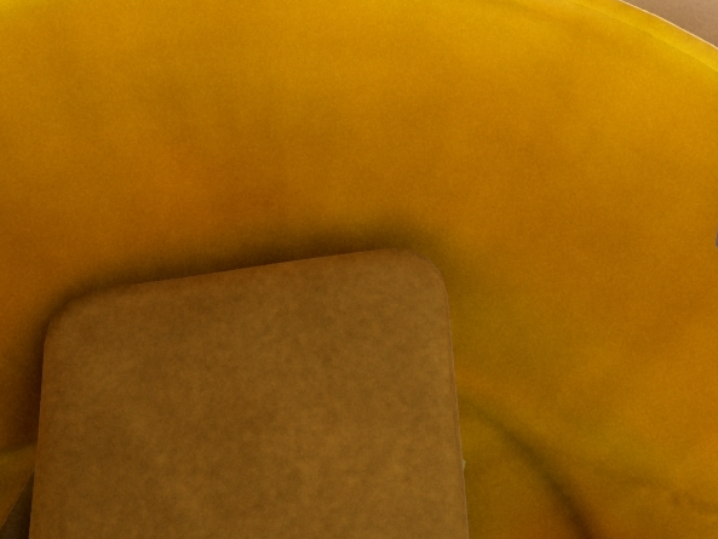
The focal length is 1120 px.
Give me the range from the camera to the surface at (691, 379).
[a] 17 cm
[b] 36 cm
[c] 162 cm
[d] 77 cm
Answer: a
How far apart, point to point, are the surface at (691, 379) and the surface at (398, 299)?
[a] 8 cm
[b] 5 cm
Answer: b
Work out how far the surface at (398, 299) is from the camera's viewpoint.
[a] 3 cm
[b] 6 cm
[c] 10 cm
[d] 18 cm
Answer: d
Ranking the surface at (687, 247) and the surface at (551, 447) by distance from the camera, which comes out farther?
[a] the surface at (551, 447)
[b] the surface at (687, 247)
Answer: a
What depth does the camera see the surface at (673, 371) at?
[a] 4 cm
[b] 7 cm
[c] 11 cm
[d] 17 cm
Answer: d
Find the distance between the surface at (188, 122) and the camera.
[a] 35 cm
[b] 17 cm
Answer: b
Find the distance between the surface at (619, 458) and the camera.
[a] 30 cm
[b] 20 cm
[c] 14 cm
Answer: b
